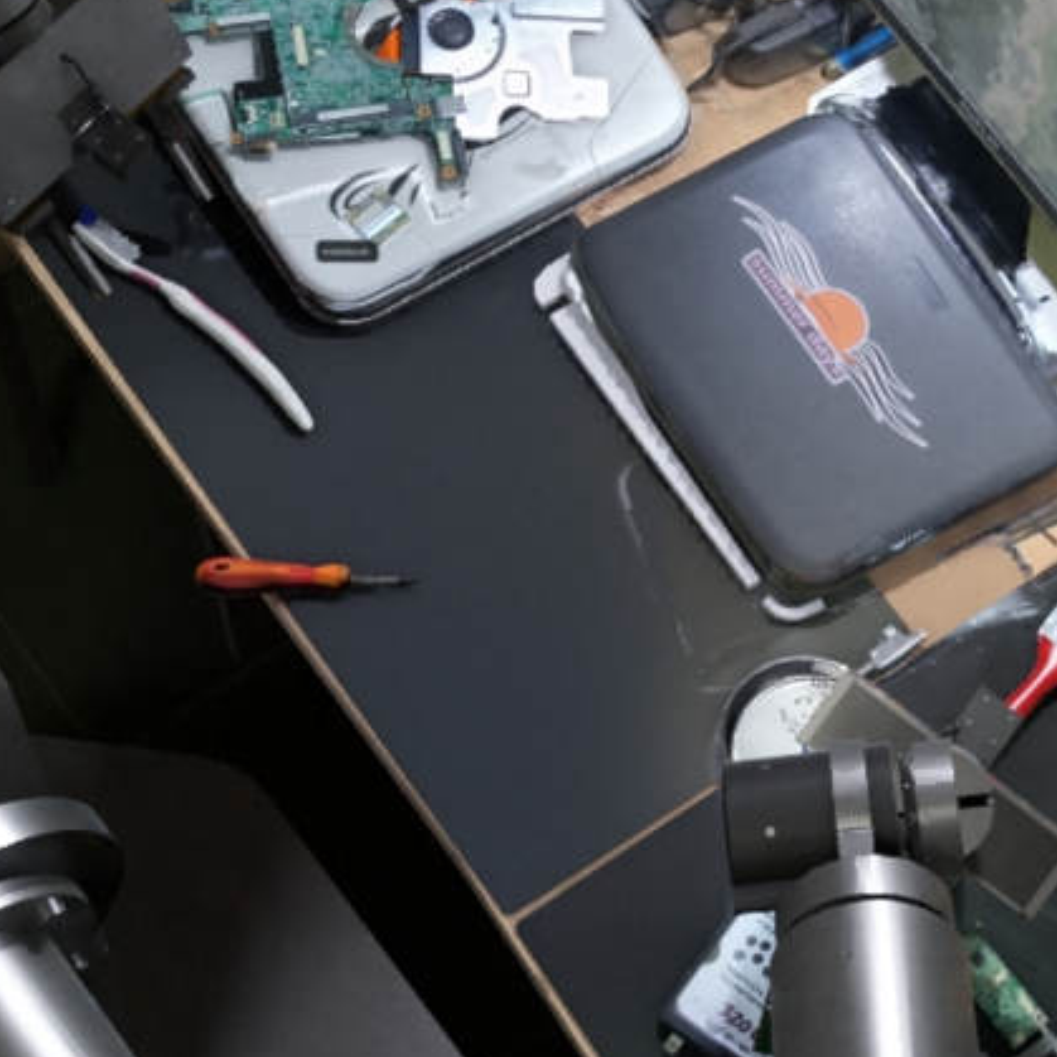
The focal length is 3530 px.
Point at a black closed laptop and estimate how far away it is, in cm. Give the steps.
Location: (838, 336)
Edges: (678, 448), (978, 242)
Size in pixels = √((978 − 678)² + (448 − 242)²) = 364 px
Physical size ≈ 21.9 cm
Distance from the camera = focal length × physical size ÷ size in pixels = 3530 × 21.9 ÷ 364 = 212.4 cm
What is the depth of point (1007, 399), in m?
2.016
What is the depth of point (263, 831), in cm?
227.5
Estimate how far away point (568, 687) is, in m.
1.943
